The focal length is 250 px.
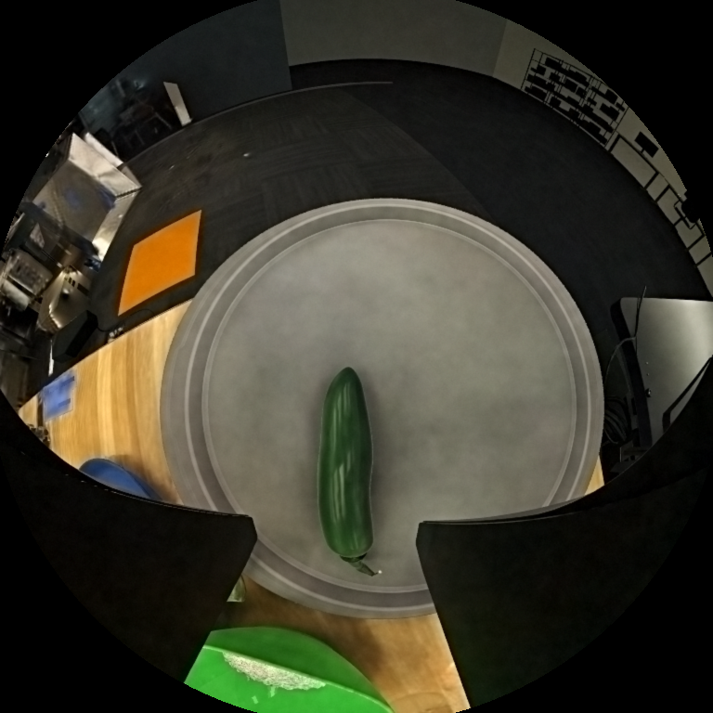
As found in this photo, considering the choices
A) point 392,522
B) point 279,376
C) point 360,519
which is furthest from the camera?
point 279,376

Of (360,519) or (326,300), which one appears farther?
(326,300)

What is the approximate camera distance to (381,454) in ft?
0.48

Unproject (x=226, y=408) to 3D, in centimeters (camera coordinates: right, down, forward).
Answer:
(-8.8, 3.5, 15.5)

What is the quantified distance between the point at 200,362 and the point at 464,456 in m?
0.19

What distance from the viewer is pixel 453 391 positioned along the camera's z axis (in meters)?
0.16

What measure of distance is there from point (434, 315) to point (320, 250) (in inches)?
4.09

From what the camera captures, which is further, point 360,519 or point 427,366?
point 427,366

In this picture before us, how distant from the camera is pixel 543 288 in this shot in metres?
0.18

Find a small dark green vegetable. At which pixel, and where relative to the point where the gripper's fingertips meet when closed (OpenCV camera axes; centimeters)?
[348,522], offset (0.4, 2.1, 3.5)

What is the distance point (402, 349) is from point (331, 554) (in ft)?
0.47

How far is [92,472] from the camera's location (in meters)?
0.12

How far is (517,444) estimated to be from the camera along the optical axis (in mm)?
146

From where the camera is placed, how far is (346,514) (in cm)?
10.9

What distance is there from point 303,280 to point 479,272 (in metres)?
0.14

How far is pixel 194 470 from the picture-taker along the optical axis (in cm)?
13.3

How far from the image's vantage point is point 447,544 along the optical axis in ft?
0.15

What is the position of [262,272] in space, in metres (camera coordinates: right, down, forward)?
(-0.076, -0.067, 0.188)
